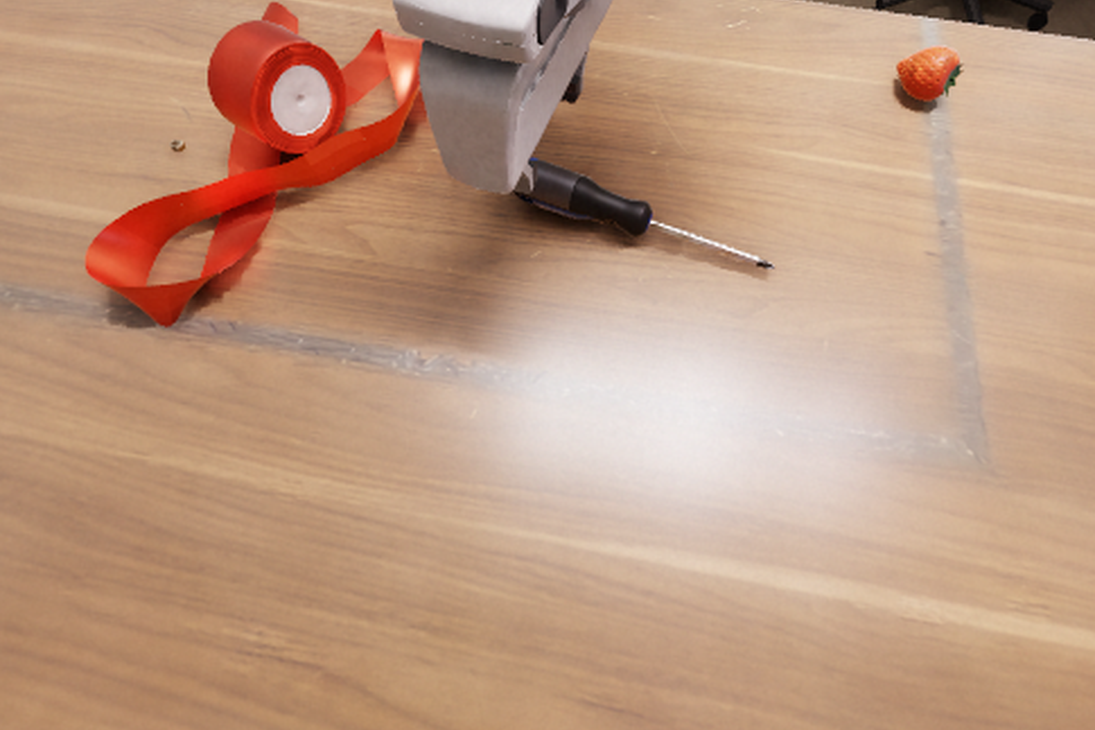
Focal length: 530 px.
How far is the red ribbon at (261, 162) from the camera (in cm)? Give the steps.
True span ~ 23.8 cm
Edges: (159, 325), (329, 56)
Apparent span = sqrt((329 - 159)**2 + (325 - 56)**2) = 318 px
Depth = focal length * true span / apparent span = 530 * 23.8 / 318 = 39.7 cm
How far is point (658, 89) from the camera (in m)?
0.490
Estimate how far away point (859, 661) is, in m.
0.301
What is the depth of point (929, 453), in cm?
35.2
